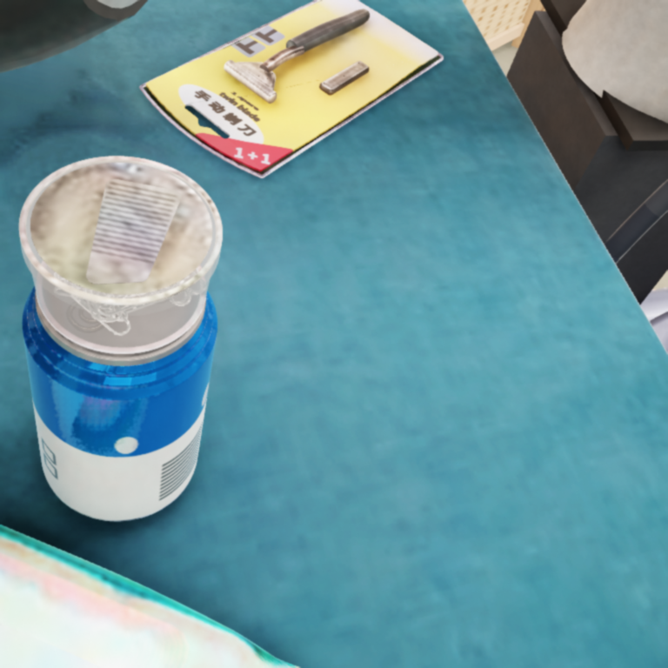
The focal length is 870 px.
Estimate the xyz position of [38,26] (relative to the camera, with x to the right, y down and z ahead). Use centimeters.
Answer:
(-5.1, -5.3, 15.1)

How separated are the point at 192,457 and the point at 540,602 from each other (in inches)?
6.46

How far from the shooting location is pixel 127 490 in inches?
13.13

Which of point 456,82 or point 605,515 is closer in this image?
point 605,515

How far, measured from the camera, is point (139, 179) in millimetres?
277

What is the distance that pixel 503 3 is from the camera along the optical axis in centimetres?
176.7

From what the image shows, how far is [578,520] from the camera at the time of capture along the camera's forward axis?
1.340 ft

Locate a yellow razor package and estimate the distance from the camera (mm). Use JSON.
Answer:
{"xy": [250, 98], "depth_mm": 535}

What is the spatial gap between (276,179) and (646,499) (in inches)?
10.36

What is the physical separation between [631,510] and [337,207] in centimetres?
22.6

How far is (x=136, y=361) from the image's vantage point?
0.274 meters

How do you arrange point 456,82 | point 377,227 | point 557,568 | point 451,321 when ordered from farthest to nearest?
point 456,82, point 377,227, point 451,321, point 557,568

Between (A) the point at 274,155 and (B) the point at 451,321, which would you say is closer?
(B) the point at 451,321

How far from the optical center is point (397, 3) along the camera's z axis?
0.634 meters

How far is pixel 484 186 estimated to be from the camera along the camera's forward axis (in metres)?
0.534

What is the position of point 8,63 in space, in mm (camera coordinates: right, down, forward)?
(-61, -51, 163)

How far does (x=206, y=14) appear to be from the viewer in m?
0.581
